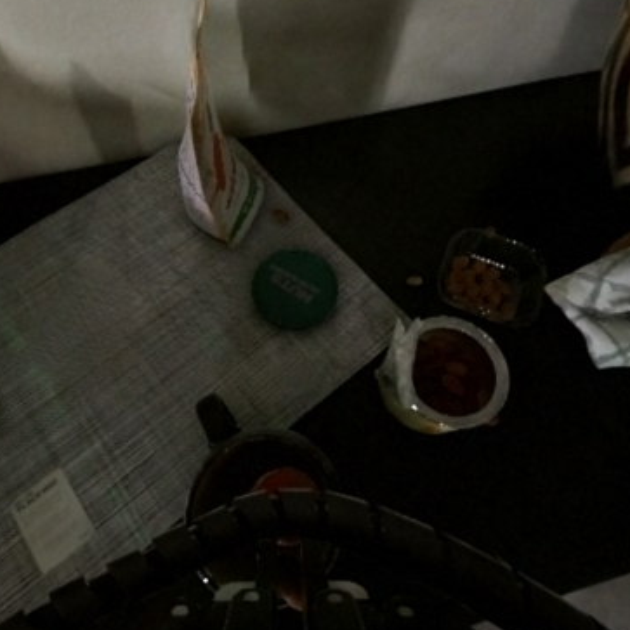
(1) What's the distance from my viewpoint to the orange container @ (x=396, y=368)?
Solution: approximately 0.323 m
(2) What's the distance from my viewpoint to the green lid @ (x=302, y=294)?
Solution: approximately 0.398 m
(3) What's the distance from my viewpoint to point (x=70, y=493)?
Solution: approximately 0.327 m
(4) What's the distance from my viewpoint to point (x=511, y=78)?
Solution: approximately 0.521 m
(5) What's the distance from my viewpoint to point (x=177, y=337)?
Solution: approximately 0.379 m
